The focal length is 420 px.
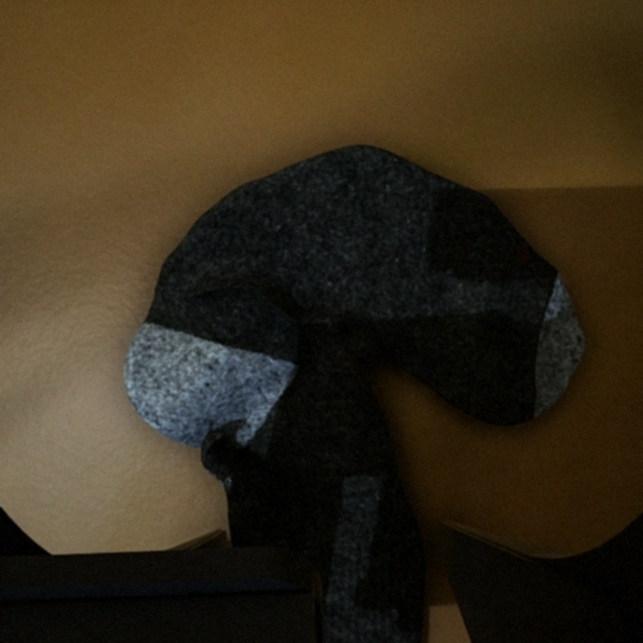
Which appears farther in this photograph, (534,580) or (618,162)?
(618,162)

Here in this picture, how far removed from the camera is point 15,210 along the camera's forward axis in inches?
6.06

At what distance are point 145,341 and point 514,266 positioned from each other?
12.9 cm

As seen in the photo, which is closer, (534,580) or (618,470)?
(534,580)

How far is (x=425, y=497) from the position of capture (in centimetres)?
15.5

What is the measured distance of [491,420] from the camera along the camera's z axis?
0.149 m

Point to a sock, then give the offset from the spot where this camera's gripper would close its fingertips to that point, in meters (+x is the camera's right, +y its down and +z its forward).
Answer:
(309, 432), offset (-0.008, -0.038, -0.005)

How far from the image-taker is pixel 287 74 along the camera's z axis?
0.507ft

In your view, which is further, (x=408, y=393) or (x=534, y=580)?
(x=408, y=393)

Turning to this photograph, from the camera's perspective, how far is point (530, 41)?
157 millimetres

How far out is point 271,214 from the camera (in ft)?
0.438

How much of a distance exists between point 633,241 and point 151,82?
0.617ft

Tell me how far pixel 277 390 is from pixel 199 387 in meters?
0.026

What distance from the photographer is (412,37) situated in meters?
0.156

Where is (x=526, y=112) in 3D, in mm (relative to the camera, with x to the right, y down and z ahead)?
(76, -77, 157)

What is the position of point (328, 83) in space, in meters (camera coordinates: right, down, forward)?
(0.002, -0.087, 0.155)

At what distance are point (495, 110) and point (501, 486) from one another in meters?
0.139

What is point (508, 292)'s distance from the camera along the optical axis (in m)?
0.150
